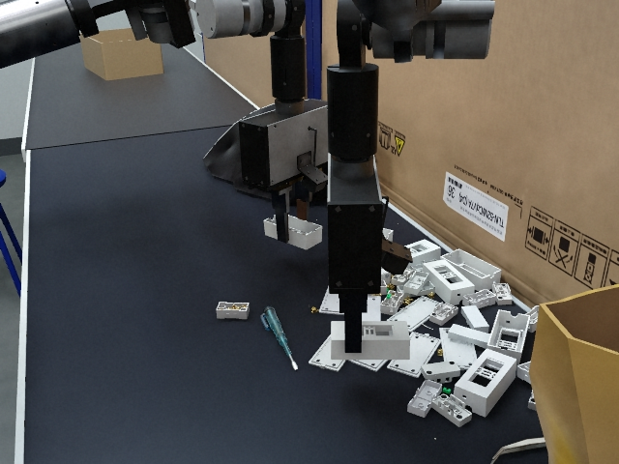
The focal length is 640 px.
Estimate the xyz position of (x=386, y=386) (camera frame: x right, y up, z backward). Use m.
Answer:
(0.081, -0.162, -0.675)

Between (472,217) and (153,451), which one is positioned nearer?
(153,451)

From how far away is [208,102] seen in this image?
1810mm

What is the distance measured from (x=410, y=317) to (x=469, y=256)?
6.13 inches

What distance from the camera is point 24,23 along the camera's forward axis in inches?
36.04

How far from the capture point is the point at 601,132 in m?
0.661

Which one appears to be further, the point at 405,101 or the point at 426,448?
the point at 405,101

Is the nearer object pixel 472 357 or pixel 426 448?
pixel 426 448

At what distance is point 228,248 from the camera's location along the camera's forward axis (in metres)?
0.975

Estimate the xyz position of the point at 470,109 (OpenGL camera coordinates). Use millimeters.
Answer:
(216, 164, -864)

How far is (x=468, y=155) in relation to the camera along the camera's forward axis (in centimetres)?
88.4

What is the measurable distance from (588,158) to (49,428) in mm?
615

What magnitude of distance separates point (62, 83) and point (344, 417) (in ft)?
5.939

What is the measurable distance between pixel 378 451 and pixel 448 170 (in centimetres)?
47.4

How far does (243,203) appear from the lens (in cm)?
113.6

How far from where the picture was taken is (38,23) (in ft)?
3.023

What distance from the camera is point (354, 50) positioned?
1.658 feet
